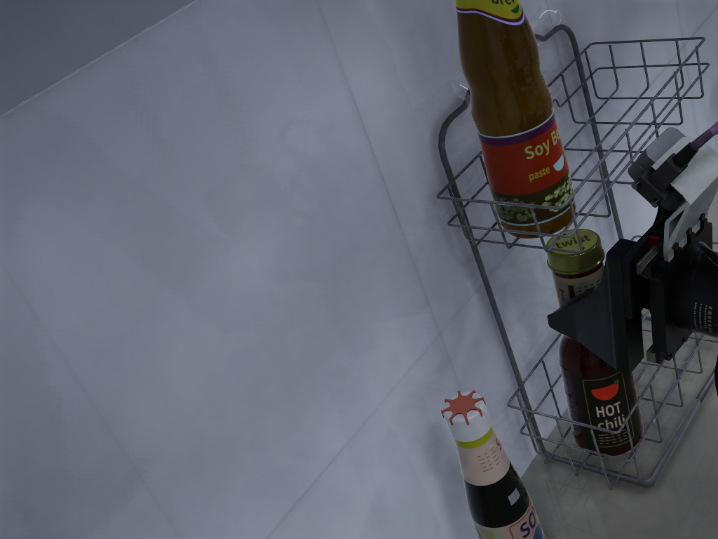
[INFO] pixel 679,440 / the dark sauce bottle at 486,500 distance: 228 mm
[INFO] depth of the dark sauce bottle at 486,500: 618 mm
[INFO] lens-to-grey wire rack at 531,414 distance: 763 mm
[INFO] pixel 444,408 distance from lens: 601 mm
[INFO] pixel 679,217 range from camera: 576 mm
